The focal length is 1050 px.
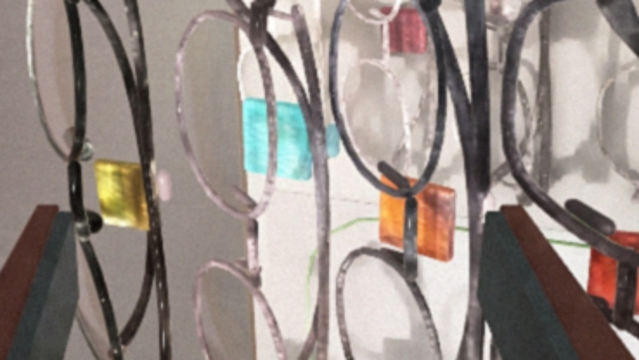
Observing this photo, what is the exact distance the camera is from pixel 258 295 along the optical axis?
0.286 metres

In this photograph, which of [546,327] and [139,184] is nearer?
[546,327]

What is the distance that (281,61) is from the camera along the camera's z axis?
0.910ft

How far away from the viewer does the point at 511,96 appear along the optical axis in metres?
0.263

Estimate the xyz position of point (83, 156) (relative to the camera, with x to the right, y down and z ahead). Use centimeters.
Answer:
(-6.8, -0.7, 29.8)

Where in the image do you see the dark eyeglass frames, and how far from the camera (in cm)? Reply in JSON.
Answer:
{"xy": [381, 338], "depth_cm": 28.5}

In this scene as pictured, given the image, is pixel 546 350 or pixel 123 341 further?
pixel 123 341

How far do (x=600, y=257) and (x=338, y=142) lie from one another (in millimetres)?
73

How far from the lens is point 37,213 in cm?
19.4

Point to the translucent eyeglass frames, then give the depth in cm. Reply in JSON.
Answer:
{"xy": [231, 322], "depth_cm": 30.2}

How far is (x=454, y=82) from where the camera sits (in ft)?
0.861

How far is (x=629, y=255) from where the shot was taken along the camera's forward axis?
24.7cm

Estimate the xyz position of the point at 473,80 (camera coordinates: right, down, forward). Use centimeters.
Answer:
(3.7, -2.4, 25.9)

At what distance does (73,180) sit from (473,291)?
0.113 metres

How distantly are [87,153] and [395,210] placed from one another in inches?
3.52

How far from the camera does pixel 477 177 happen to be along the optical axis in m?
0.271

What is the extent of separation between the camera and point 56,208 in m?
0.197

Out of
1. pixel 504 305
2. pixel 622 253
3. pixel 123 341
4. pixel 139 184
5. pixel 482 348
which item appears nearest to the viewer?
pixel 504 305

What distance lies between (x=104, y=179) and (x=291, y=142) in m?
0.064
